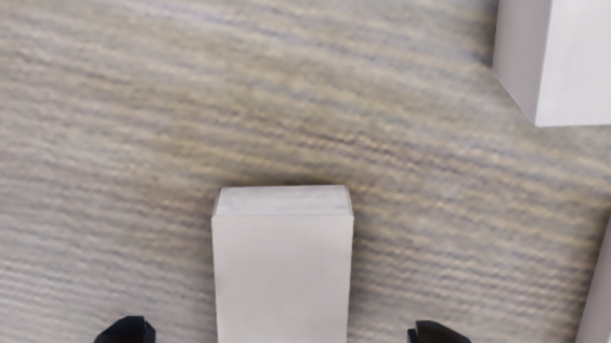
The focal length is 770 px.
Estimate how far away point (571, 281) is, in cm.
19.1
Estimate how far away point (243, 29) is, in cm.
16.0
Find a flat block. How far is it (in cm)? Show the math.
Position in the image: (272, 342)
Edge pixels: (215, 302), (348, 302)
Apparent span = 348 - 215 = 133 px
Actual span ~ 3.1 cm
Distance = focal length * actual span / apparent span = 770 * 3.1 / 133 = 17.9 cm
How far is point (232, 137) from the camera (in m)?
0.172
